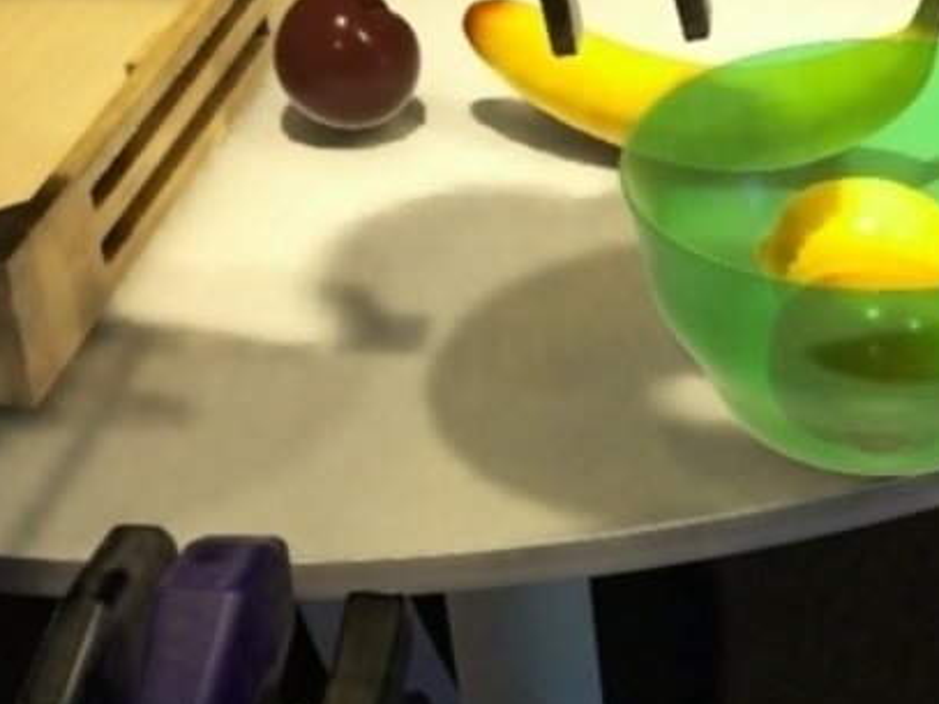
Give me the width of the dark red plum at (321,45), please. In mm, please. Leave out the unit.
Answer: 55
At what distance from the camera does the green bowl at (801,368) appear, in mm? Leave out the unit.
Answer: 608
